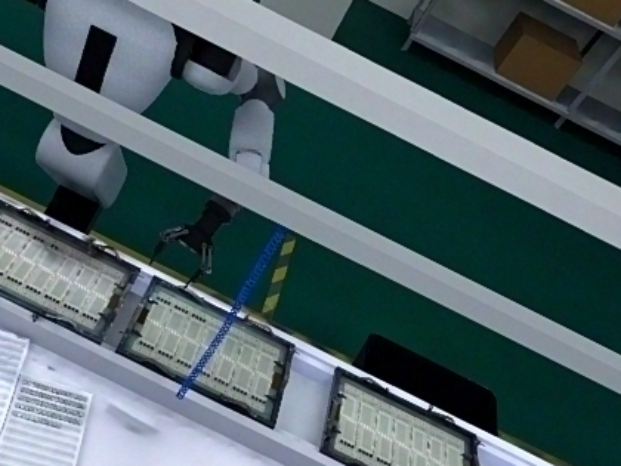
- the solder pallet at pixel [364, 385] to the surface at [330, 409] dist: 0.14 m
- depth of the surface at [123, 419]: 1.44 m
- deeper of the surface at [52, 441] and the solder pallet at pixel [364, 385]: the solder pallet at pixel [364, 385]
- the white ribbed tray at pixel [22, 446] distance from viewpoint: 1.29 m
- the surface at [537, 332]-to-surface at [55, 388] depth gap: 0.48 m
